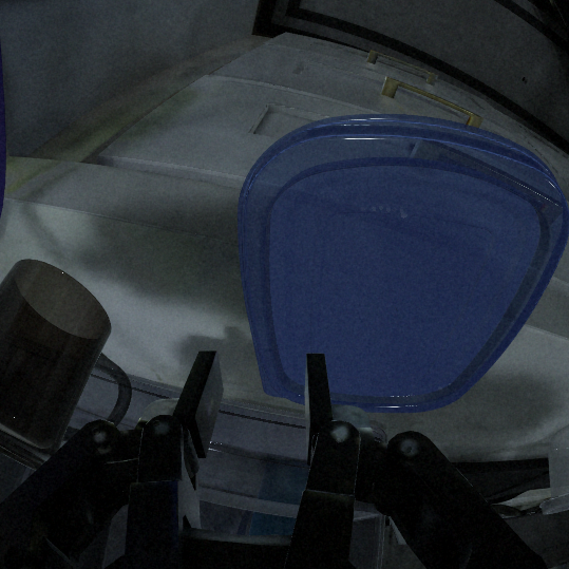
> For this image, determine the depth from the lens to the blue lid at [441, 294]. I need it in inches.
4.7 inches
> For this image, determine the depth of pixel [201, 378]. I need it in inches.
4.3 inches
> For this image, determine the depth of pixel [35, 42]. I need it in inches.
5.2 inches
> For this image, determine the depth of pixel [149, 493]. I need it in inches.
2.4 inches
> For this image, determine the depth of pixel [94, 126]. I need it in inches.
8.1 inches
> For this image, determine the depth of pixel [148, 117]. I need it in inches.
7.8 inches
